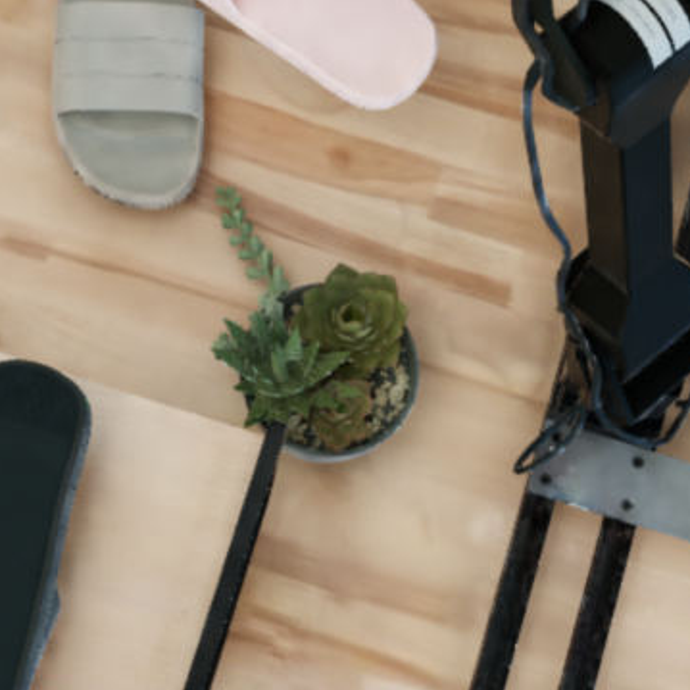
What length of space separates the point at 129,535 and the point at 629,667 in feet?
1.17

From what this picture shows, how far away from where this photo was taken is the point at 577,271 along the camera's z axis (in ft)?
4.74

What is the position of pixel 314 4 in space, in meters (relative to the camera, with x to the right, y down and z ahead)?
(-0.020, -0.218, 1.548)

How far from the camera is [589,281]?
4.693ft

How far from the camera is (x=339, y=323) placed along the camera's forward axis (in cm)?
151.9

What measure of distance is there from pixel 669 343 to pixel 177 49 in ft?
1.25

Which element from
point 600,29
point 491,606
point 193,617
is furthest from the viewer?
point 491,606

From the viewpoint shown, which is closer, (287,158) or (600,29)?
(600,29)

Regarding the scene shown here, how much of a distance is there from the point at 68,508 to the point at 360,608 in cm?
27.7

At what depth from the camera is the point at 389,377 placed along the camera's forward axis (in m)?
1.54

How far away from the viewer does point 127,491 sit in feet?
4.60

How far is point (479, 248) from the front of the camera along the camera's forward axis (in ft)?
5.33

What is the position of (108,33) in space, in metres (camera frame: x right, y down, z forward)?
(-0.154, -0.203, 1.577)

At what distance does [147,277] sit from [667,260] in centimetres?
36.6

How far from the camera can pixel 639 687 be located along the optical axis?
60.93 inches

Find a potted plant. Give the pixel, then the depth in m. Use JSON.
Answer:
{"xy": [345, 396], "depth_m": 1.504}

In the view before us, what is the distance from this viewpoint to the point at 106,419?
4.633 ft

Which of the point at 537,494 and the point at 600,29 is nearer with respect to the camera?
the point at 600,29
